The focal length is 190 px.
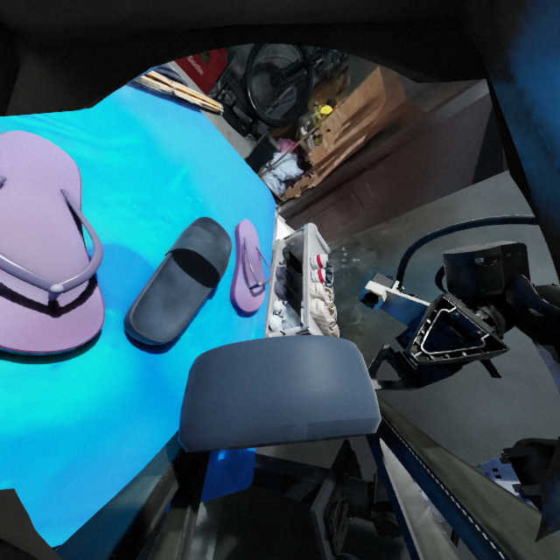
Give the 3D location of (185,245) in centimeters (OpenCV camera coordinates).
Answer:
(-15.0, -5.5, 30.5)

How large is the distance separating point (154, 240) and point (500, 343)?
1.451ft

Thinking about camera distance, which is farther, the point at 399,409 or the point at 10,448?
the point at 399,409

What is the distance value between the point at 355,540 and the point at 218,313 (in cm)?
88.3

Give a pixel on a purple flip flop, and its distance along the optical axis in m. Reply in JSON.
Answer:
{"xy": [246, 262], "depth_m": 0.453}

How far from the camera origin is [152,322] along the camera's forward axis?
0.259m

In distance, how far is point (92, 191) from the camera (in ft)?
0.895

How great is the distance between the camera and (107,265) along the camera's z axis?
257 millimetres

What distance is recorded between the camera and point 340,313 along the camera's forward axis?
1096 millimetres

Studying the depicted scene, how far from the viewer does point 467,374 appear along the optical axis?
65.5 cm

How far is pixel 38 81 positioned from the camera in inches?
0.45

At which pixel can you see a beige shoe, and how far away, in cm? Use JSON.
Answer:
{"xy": [315, 311], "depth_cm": 71.8}

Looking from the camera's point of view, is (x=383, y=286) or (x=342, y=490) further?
(x=342, y=490)

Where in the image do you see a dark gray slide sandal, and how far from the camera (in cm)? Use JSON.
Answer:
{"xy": [255, 386], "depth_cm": 5.2}

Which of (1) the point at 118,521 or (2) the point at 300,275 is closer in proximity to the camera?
(1) the point at 118,521

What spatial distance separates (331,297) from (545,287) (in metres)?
0.696

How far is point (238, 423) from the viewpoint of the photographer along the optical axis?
4.8cm

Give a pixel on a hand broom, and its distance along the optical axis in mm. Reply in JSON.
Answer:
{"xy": [202, 103], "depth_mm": 531}

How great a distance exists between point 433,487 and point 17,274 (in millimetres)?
289

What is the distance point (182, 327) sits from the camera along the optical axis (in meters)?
0.280

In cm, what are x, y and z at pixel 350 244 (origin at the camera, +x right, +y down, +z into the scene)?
(49.2, -24.7, 134.5)
